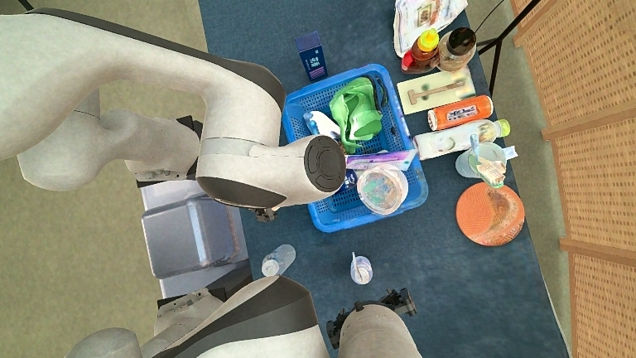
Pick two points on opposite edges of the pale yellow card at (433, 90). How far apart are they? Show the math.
Actual size ~ 18.5 cm
Edge pixels: (400, 99), (472, 80)
Apparent size = sqrt((472 - 400)**2 + (99 - 80)**2) = 74 px
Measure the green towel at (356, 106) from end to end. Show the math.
Actual size ~ 14.6 cm
Edge pixels: (348, 83), (368, 140)
Apparent size = sqrt((368 - 348)**2 + (140 - 83)**2) = 60 px
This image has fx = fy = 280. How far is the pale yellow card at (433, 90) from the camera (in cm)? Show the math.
Distance from the camera = focal length * actual size / apparent size = 280 * 18.5 / 74 = 70.0 cm
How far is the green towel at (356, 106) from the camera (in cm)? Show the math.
Distance from the camera = focal length * actual size / apparent size = 280 * 14.6 / 60 = 68.1 cm
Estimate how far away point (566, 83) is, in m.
1.17
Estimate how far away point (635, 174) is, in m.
0.95
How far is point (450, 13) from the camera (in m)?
0.72
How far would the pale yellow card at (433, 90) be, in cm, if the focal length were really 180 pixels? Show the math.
Distance from the camera = focal length * actual size / apparent size = 180 * 18.5 / 74 = 45.0 cm
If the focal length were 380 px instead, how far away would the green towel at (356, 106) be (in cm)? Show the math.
Distance from the camera = focal length * actual size / apparent size = 380 * 14.6 / 60 = 92.5 cm
